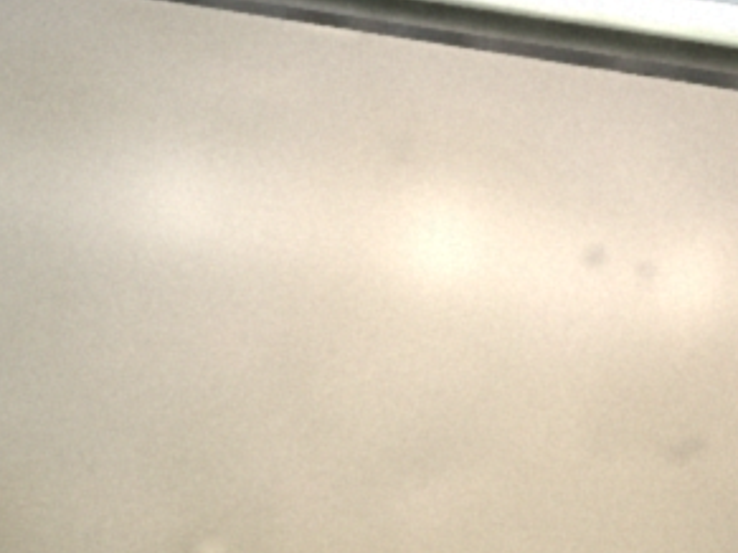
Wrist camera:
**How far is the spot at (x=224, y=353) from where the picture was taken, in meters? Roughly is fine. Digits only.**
0.21

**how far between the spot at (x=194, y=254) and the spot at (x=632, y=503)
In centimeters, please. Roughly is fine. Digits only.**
9

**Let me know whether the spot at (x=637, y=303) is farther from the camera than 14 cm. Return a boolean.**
true

